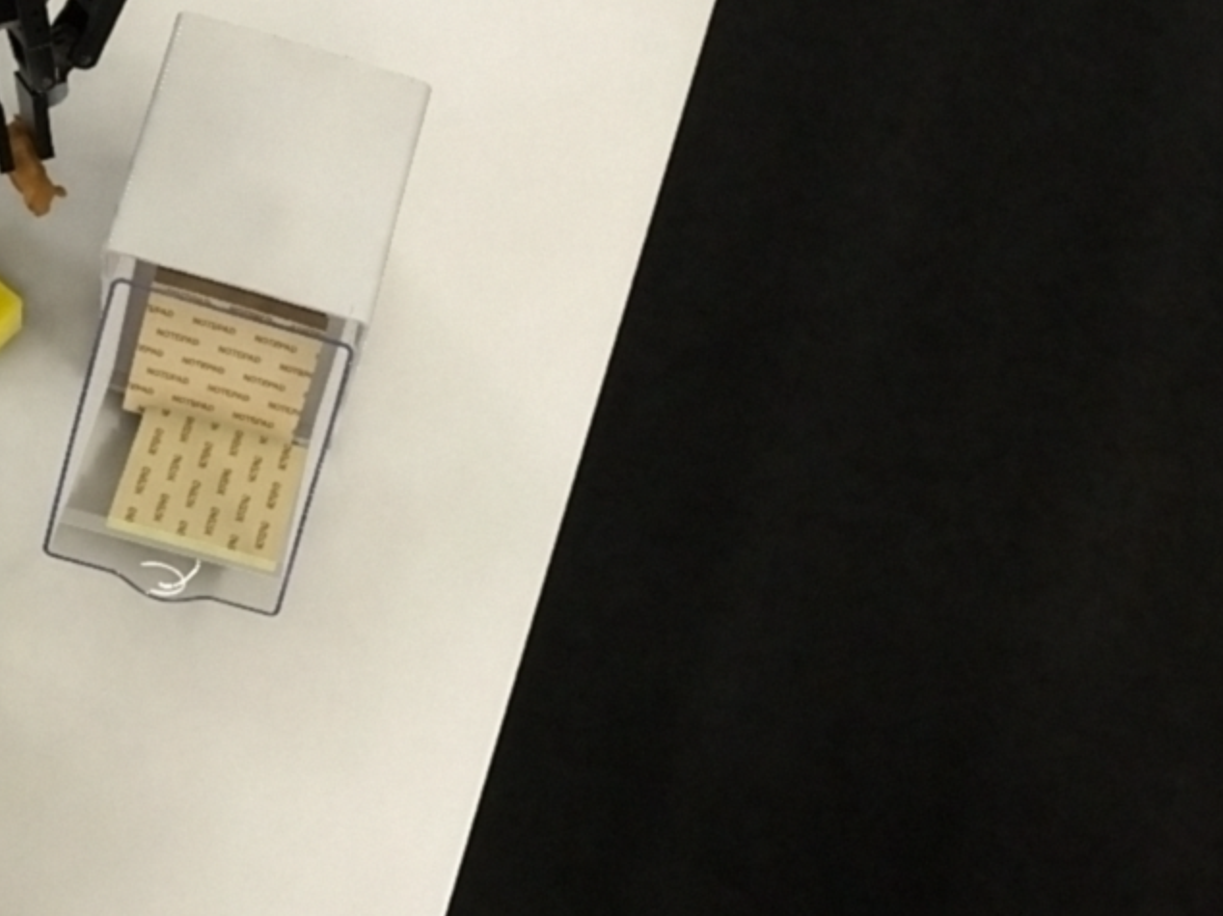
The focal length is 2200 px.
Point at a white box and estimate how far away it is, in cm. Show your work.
Pixel: (301, 147)
Endpoints: (147, 597), (305, 44)
Size in pixels = sqrt((305 - 147)^2 + (597 - 44)^2) = 575 px
True size: about 24.7 cm
Depth = focal length * true size / size in pixels = 2200 * 24.7 / 575 = 94.5 cm
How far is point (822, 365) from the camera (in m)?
2.033
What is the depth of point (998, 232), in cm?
213.0
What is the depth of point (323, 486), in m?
1.033
